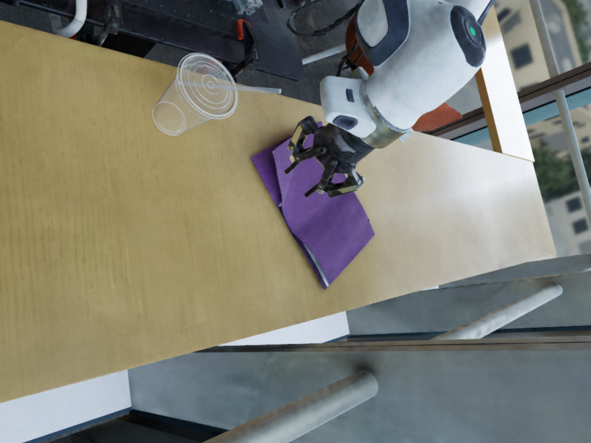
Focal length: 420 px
> Distance between the straw at pixel 262,89 and the spot at pixel 309,33 please
Use cm.
My estimate is 192.3 centimetres.
> What's the depth of the straw at pixel 262,89 in this frame in cm?
Around 55.3 centimetres.
> Camera distance of the white tube at pixel 73,29 in cm?
It's 60.3 centimetres away.
> How far back from the lens is the spot at pixel 81,379 in cm?
Close to 50.8 centimetres.
> Which sits further from the lens, the spot at pixel 512,111 or the spot at pixel 187,256?
My answer is the spot at pixel 512,111.
> What's the length of the vector from the white tube at pixel 73,29 to the spot at pixel 512,111 in cm?
Close to 195.9 centimetres.
> How much farther from the viewer is the spot at pixel 527,258 than the spot at pixel 85,321 in cm?
Roughly 117.1 centimetres farther from the camera.
> What's the camera depth reading for the spot at pixel 142,392 in cm?
Somewhere near 115.8 centimetres.
